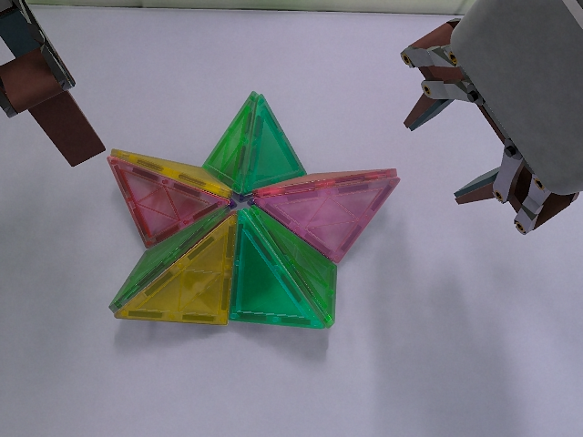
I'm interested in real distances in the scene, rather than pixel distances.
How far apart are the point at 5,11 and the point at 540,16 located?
0.231 m

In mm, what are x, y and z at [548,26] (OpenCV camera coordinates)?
(80, -60, 211)

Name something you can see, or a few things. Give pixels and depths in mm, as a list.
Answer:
- green triangle tile (276, 296): 416 mm

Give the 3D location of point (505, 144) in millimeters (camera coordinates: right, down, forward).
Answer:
(92, -32, 291)

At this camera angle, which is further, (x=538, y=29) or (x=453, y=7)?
(x=453, y=7)

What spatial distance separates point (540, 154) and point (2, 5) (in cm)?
23.1

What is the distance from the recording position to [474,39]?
0.841 ft

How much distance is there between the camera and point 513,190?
12.55 inches

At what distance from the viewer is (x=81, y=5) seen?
66.7 cm

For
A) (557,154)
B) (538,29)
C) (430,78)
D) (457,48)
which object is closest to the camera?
(538,29)

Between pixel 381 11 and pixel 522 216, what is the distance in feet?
1.228

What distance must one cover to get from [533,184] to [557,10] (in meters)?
0.104

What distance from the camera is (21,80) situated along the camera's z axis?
306 mm

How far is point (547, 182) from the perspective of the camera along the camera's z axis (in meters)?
0.270

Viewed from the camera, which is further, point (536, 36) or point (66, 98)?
point (66, 98)

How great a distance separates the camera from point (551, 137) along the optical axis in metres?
0.248

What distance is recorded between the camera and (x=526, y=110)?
0.253 m

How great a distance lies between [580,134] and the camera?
23.0 cm
